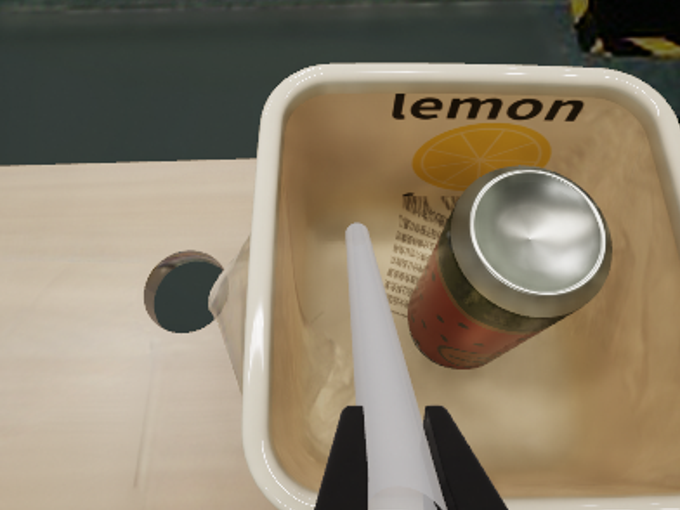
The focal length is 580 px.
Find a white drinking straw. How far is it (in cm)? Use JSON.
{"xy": [401, 502], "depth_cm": 9.4}
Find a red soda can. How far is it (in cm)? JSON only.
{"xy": [543, 241], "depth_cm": 20.3}
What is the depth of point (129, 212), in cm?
36.0
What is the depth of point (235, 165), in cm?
37.4
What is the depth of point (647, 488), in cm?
19.8
